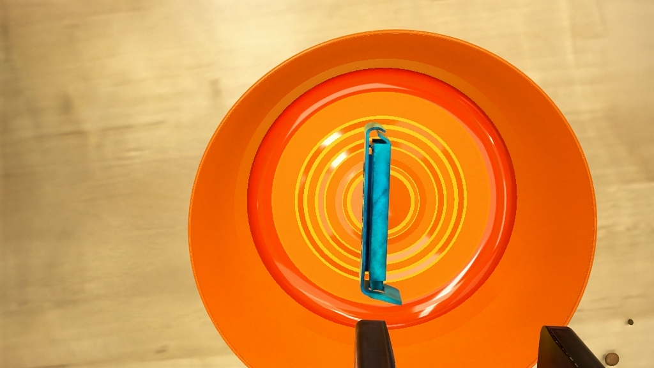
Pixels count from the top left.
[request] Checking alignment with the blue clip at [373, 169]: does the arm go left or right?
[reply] With the gripper as reference, the blue clip at [373, 169] sits to the left.
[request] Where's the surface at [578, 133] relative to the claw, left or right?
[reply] The surface at [578, 133] is positioned to the gripper's right.
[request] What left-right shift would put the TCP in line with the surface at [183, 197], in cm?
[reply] The left/right displacement of the surface at [183, 197] relative to the tool tip is 8.7 centimetres to the left.
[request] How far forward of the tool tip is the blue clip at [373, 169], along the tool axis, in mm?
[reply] Only counting the approach direction, the blue clip at [373, 169] is forward of the fingertip plane by 64 millimetres.
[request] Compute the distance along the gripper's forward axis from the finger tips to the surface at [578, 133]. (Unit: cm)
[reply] The forward offset of the surface at [578, 133] from the gripper's fingertips along the tool axis is 8.1 centimetres.
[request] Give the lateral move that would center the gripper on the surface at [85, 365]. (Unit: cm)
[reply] The lateral move that lines the hand up with the surface at [85, 365] is 12.8 centimetres to the left.
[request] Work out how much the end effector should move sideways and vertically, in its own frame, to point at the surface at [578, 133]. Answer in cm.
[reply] In the gripper's own frame, pointing the fingers straight at the surface at [578, 133] calls for a shift of 5.6 centimetres to the right and 4.6 centimetres up.
